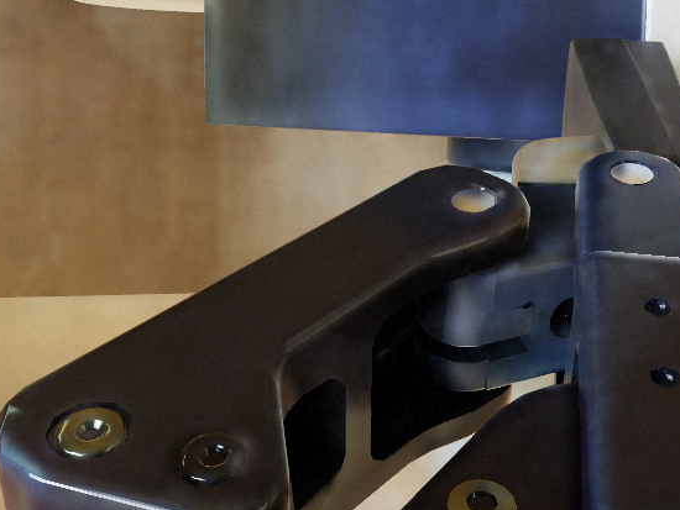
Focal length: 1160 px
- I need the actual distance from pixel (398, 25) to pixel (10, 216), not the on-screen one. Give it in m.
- approx. 0.20 metres
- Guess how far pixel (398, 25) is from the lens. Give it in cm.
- approx. 22 centimetres
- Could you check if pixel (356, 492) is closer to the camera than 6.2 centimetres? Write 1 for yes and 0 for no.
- 0
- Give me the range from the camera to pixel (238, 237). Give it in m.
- approx. 0.39 metres
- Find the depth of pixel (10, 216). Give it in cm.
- approx. 37 centimetres
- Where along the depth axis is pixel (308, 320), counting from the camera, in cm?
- approx. 10 centimetres
